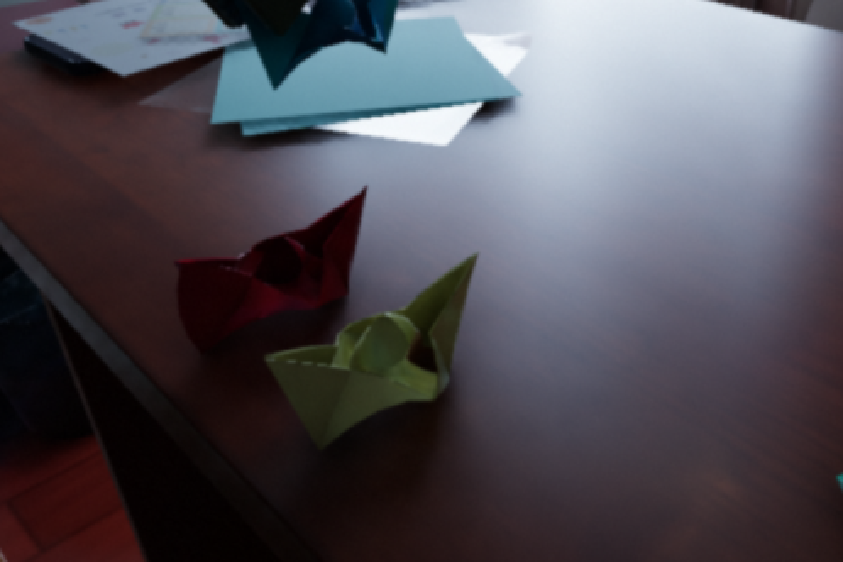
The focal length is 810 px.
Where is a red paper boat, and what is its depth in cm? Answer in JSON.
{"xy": [303, 264], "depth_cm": 28.7}
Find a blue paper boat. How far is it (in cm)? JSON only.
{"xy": [349, 14], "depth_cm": 28.0}
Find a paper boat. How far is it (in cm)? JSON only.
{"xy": [371, 378], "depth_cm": 22.9}
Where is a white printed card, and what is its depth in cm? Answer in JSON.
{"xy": [87, 34], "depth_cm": 51.1}
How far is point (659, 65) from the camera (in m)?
0.50
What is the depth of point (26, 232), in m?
0.34
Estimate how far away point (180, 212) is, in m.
0.35
